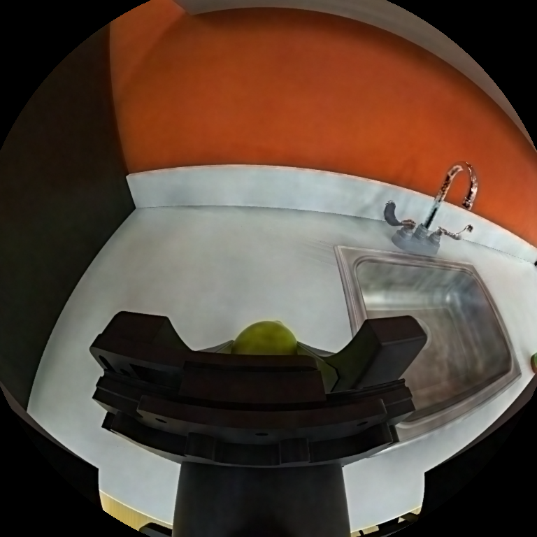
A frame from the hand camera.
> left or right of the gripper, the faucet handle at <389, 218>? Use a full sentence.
Measured against the claw, the faucet handle at <389, 218> lies right.
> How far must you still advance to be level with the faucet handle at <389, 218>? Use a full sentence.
The remaining forward travel before the fingers are even with the faucet handle at <389, 218> is 24.2cm.
